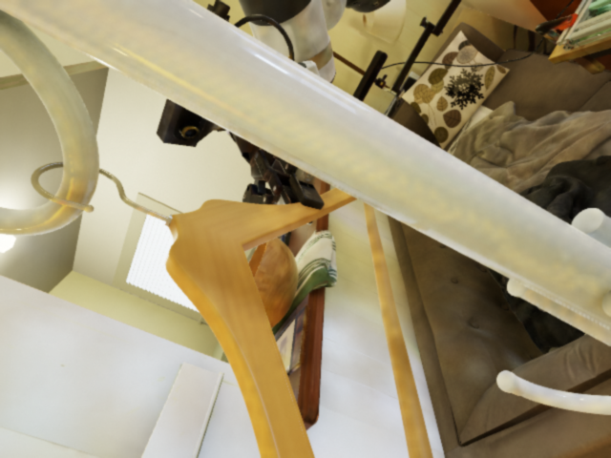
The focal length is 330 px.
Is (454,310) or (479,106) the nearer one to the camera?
(454,310)

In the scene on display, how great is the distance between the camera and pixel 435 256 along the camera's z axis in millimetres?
1070

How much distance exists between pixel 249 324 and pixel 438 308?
87.3 centimetres

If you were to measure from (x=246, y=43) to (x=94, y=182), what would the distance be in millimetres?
111

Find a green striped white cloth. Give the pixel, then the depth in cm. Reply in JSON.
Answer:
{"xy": [323, 250], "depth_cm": 87.8}

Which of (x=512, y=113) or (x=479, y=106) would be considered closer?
(x=512, y=113)

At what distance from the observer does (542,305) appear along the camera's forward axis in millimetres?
200

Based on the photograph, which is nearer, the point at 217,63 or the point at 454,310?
the point at 217,63

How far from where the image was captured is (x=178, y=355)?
57.6 centimetres

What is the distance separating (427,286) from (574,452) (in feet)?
1.716

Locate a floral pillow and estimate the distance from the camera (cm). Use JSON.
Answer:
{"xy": [446, 113], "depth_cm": 176.5}

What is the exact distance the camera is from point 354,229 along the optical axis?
1278mm

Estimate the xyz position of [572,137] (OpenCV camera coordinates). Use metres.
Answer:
(0.810, -0.277, 1.004)

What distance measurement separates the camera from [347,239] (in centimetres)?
118.9

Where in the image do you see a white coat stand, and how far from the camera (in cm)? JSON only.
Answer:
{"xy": [548, 255], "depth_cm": 15.2}

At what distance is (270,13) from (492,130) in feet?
4.670

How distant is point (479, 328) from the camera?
831mm

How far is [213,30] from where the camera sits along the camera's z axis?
0.121m

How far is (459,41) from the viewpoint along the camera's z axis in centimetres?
169.8

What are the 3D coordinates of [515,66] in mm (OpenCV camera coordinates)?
(1000, -777, 1578)
